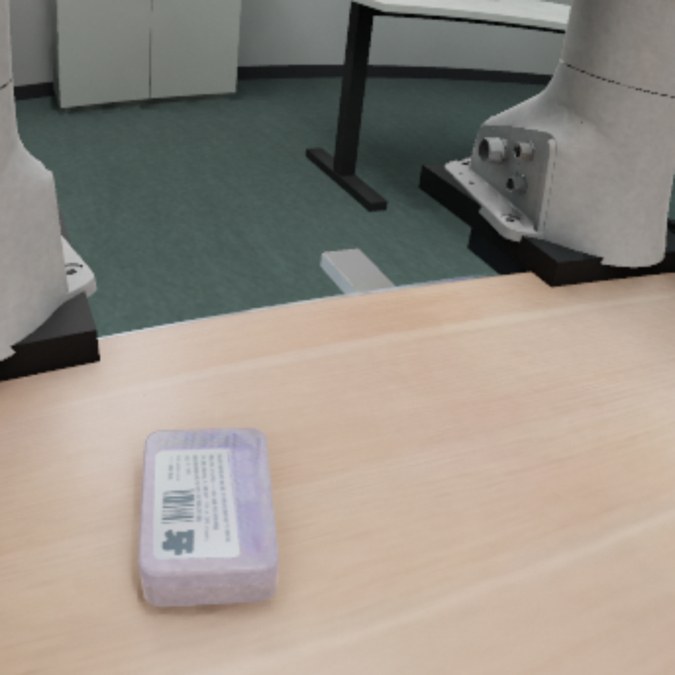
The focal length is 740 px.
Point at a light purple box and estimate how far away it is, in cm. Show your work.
Pixel: (207, 515)
Edge pixels: (139, 517), (274, 517)
Size in pixels = 274 − 139 = 135 px
Actual size ≈ 5.6 cm
Distance from the camera = focal length × actual size / size in pixels = 740 × 5.6 / 135 = 30.7 cm
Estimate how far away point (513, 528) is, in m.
0.341
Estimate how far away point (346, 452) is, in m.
0.370
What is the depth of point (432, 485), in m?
0.358
